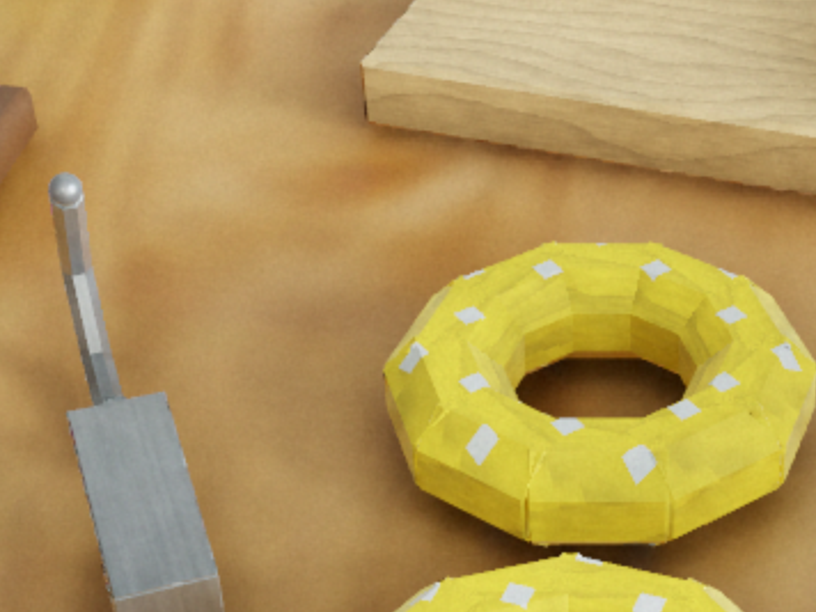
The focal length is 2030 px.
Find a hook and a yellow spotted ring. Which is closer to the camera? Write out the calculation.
Hook: at (147, 578), depth ~ 22.9 cm
Yellow spotted ring: at (697, 338), depth ~ 26.7 cm
Depths: 22.9 < 26.7
Answer: hook
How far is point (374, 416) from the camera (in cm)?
27.4
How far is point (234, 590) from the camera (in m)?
0.247
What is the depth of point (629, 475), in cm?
24.4
